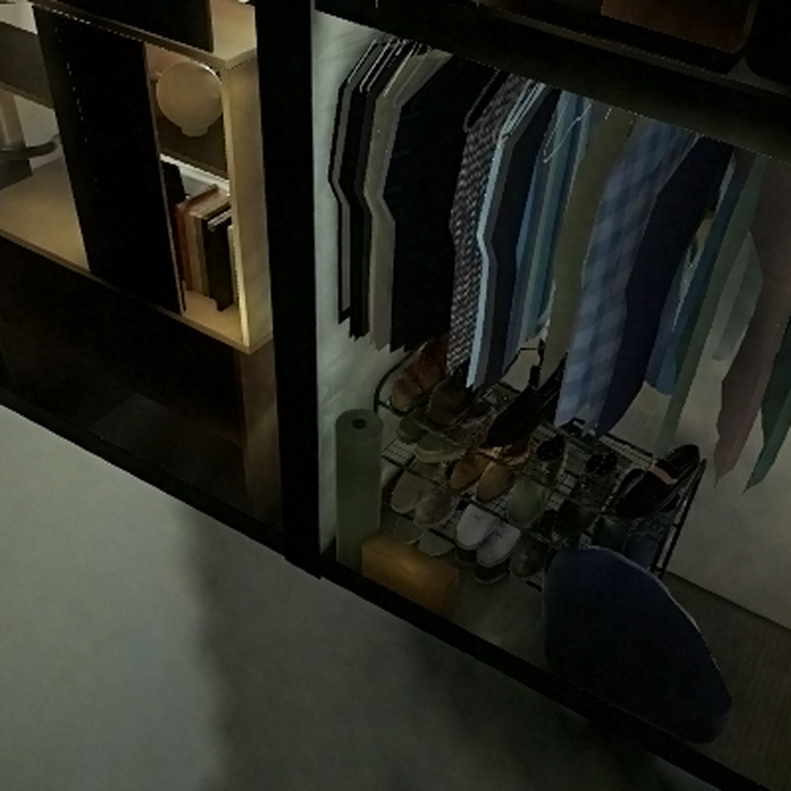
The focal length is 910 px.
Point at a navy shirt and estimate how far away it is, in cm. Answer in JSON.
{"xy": [649, 307], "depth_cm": 186.3}
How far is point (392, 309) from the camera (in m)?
2.10
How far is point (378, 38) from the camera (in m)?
1.90
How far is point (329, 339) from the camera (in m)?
2.23
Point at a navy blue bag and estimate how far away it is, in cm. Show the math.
Pixel: (637, 631)
Endpoints: (541, 592), (723, 683)
Span in pixels = √((723 − 541)² + (683 − 592)²) = 203 px
Physical span ≈ 50.8 cm
Distance = focal length × physical span ÷ span in pixels = 910 × 50.8 ÷ 203 = 227.7 cm
